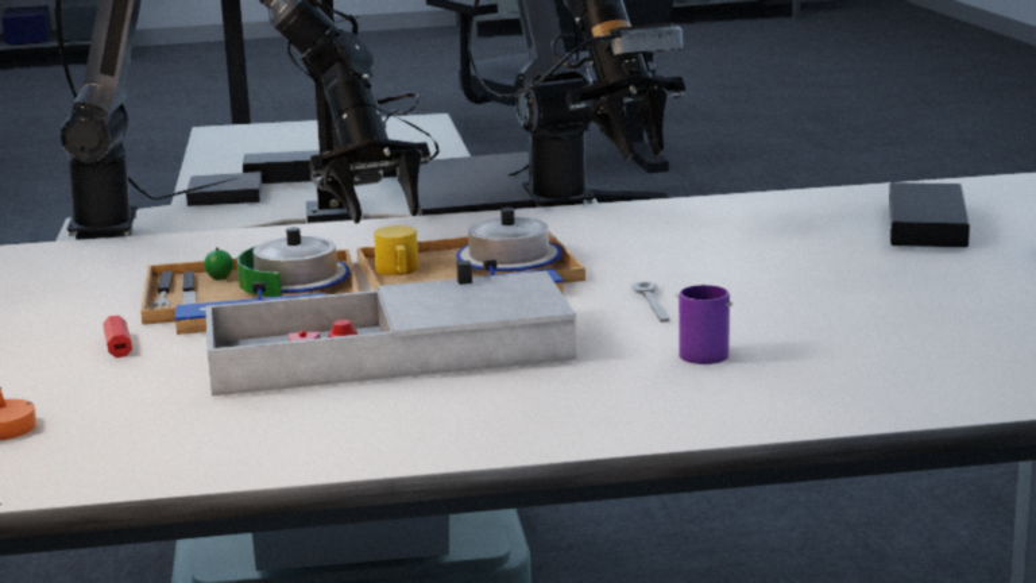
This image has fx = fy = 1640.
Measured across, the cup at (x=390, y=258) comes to 5 cm.
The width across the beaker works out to 5 cm.
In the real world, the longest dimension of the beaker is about 8 cm.
